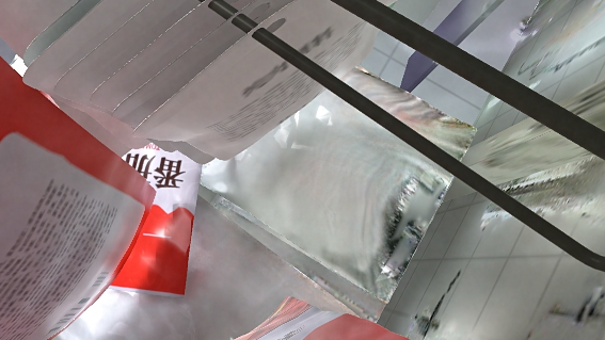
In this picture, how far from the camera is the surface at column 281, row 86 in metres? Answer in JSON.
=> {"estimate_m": 0.193}
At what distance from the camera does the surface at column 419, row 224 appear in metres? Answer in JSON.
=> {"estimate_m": 0.429}
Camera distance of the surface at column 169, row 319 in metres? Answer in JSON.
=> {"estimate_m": 0.344}
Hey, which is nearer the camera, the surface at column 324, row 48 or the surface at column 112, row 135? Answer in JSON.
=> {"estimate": "surface at column 324, row 48"}
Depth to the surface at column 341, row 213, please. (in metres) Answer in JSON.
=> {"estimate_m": 0.412}
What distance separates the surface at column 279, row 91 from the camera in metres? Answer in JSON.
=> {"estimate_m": 0.196}
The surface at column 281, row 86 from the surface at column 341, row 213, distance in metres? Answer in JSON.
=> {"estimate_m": 0.232}
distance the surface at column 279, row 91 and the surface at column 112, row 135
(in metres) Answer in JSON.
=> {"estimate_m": 0.092}
